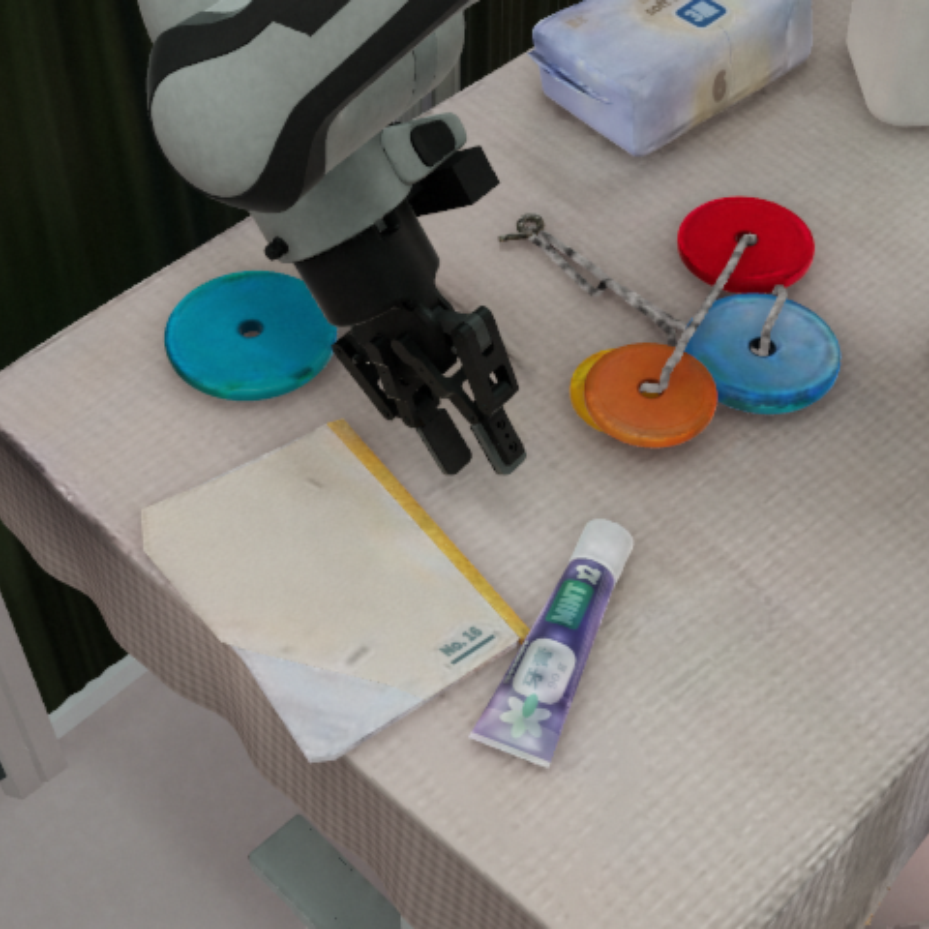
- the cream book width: 0.151 m.
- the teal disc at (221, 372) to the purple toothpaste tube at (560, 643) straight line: 0.314 m.
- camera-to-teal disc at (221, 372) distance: 1.133 m.
